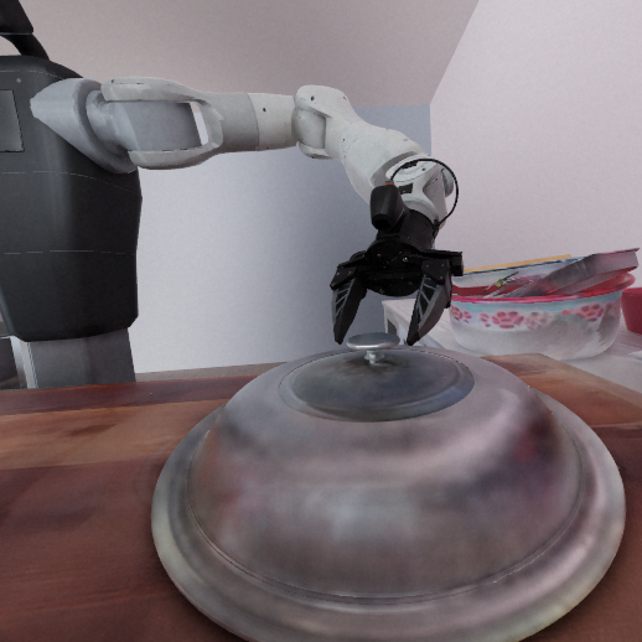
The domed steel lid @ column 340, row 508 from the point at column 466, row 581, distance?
~0.062 m

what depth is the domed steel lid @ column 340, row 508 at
Its depth is about 0.142 m.

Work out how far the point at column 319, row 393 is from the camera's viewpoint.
0.228 m or so.

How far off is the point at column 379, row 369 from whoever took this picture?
I'd say 0.244 m.

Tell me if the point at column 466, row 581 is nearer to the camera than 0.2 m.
yes

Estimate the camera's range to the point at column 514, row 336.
0.516 m.

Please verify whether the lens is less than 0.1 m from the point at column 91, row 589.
no

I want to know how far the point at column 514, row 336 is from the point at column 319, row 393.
It comes to 0.499 m.

